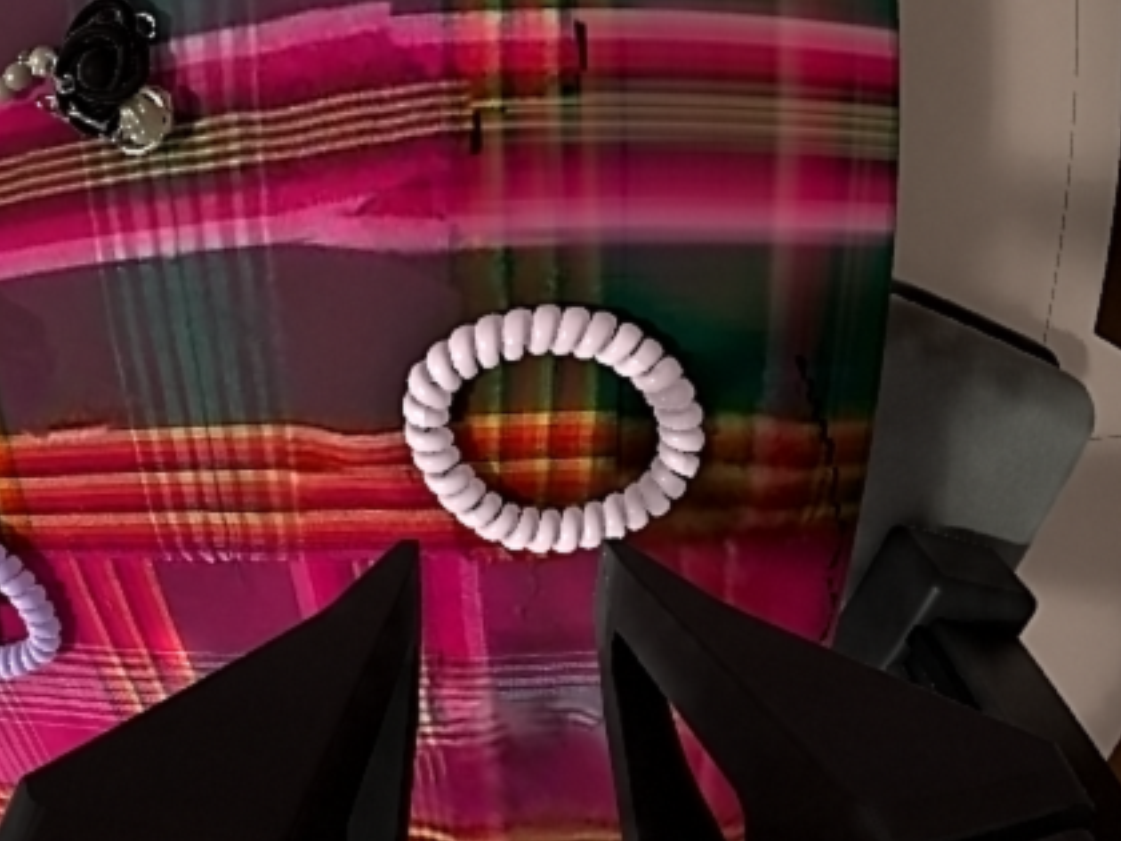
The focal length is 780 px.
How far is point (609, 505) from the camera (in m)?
0.157
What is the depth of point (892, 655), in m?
0.506
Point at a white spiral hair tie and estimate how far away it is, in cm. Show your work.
Pixel: (660, 393)
Edge pixels: (424, 475), (685, 377)
Span in the image = sqrt((685 - 424)^2 + (475 - 377)^2) = 279 px
True span ≈ 5.5 cm
Distance = focal length * true span / span in the image = 780 * 5.5 / 279 = 15.4 cm
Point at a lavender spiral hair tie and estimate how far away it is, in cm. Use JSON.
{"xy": [25, 658], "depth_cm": 18.0}
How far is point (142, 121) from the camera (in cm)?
12.3
